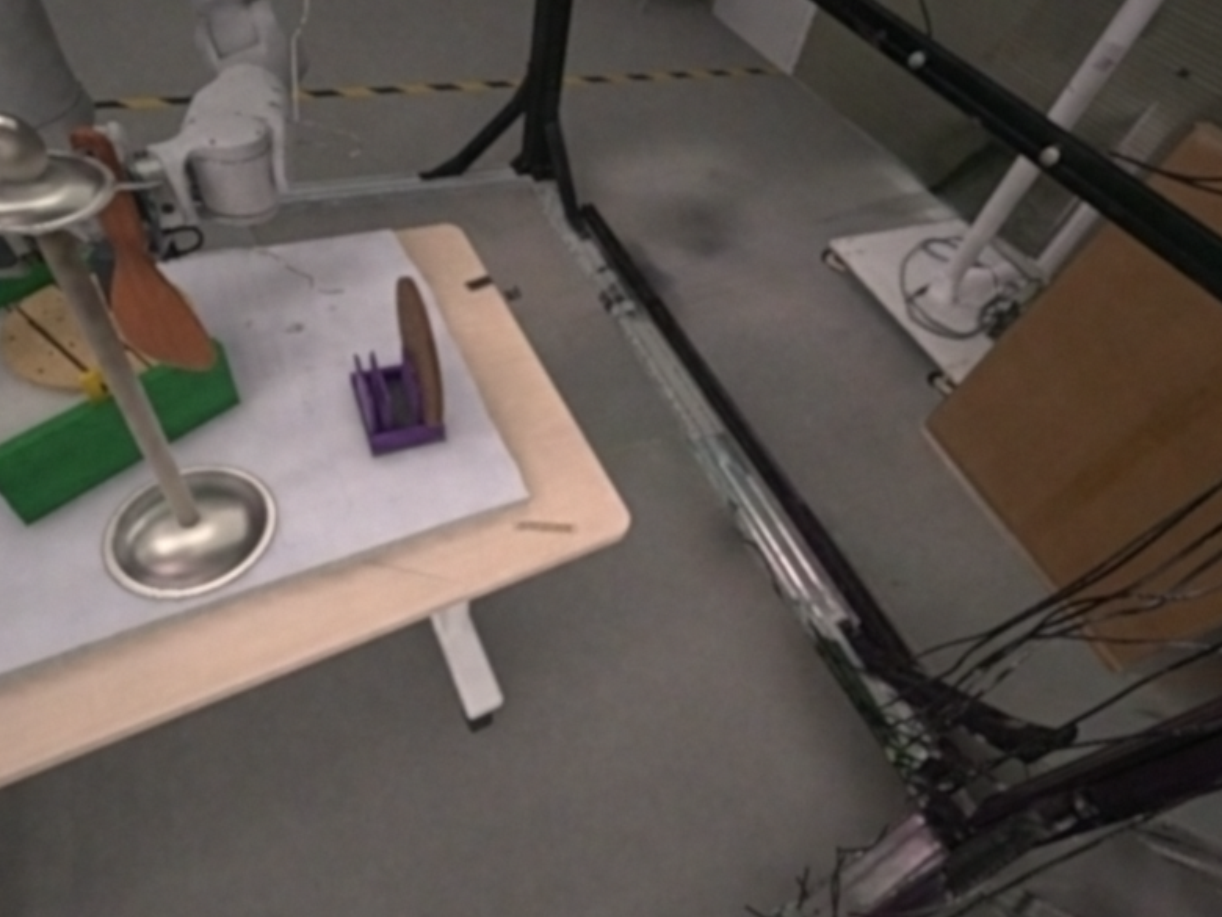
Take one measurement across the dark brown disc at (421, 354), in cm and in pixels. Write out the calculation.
True span ≈ 16.5 cm
Opposite edges: (401, 275), (439, 426)
Span in the image = √((439 - 401)² + (426 - 275)²) = 156 px
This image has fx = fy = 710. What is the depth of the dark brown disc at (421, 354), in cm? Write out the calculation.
Depth = focal length · true span / span in the image = 710 · 16.5 / 156 = 75.1 cm
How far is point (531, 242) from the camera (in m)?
2.162
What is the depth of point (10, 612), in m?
0.626
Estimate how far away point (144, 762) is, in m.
1.107
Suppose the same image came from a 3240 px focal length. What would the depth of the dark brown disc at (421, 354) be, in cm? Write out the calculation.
Depth = focal length · true span / span in the image = 3240 · 16.5 / 156 = 342.7 cm
